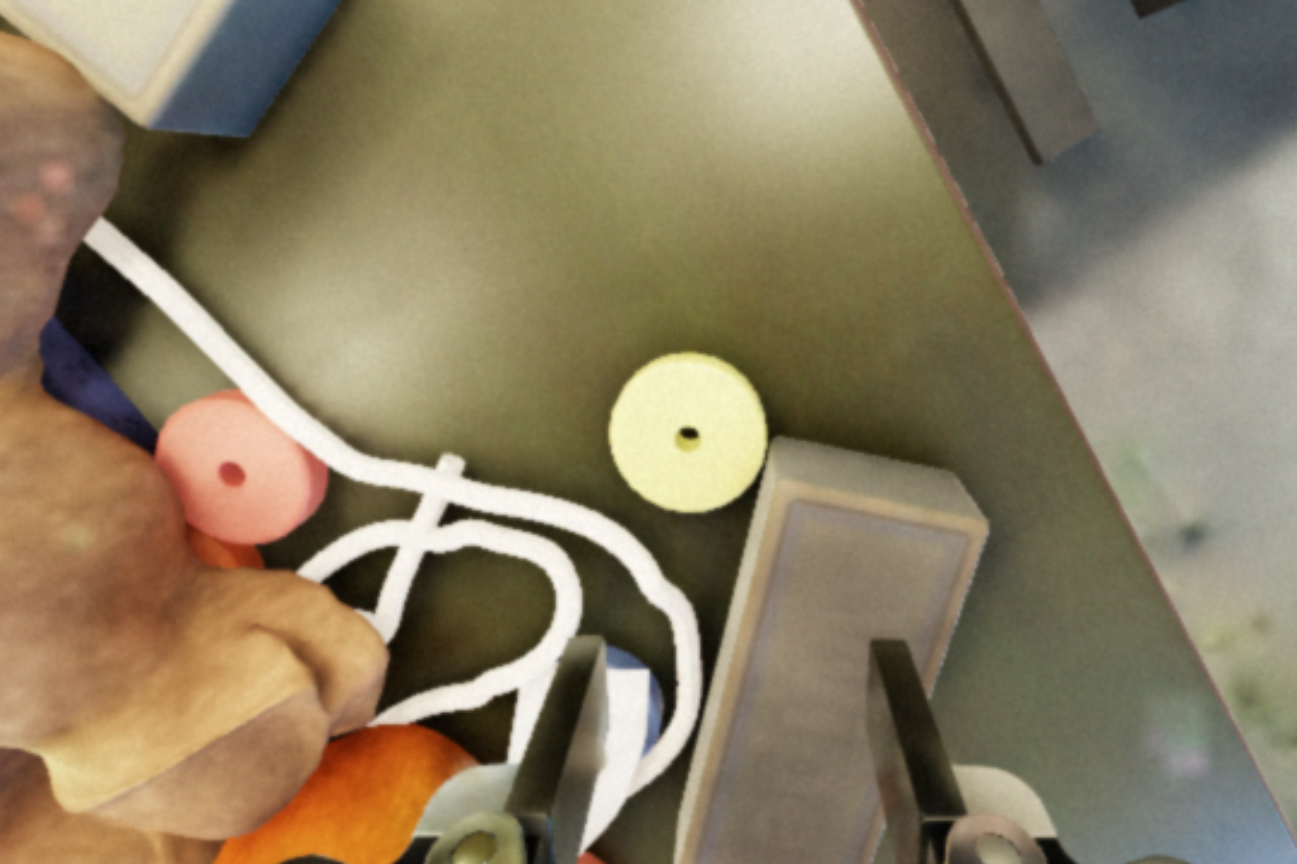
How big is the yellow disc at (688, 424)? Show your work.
Real span ≈ 4.0 cm
Endpoints: (688, 354), (688, 512)
Apparent span = 512 − 354 = 158 px
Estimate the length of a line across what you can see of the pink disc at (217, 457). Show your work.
Real span ≈ 3.9 cm
Endpoints: (171, 418), (297, 526)
Apparent span = √((297 − 171)² + (526 − 418)²) = 166 px
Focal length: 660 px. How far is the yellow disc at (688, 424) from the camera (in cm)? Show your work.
Depth = focal length × real span ÷ apparent span = 660 × 4.0 ÷ 158 = 16.7 cm
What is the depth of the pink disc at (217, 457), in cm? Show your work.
Depth = focal length × real span ÷ apparent span = 660 × 3.9 ÷ 166 = 15.5 cm
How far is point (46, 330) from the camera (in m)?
0.158
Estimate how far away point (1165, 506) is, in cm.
97.3
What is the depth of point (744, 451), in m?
0.160
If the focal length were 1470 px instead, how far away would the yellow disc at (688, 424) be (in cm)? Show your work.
Depth = focal length × real span ÷ apparent span = 1470 × 4.0 ÷ 158 = 37.2 cm
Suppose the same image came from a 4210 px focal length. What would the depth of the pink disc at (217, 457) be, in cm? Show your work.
Depth = focal length × real span ÷ apparent span = 4210 × 3.9 ÷ 166 = 98.9 cm
